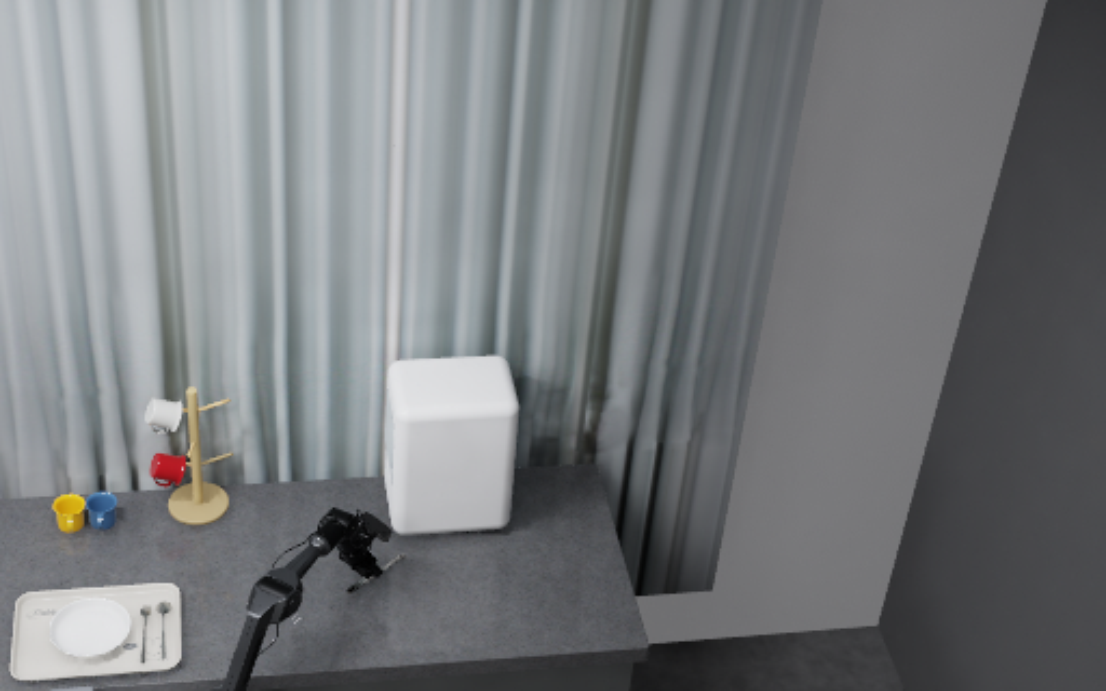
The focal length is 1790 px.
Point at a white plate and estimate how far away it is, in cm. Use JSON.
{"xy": [96, 627], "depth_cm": 415.9}
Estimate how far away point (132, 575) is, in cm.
430.8
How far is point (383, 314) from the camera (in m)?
4.364
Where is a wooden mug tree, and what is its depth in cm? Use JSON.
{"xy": [189, 502], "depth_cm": 450.3}
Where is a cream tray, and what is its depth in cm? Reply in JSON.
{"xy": [33, 657], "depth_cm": 408.0}
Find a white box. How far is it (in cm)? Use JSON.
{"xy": [428, 419], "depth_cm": 423.5}
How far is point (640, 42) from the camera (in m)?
4.019
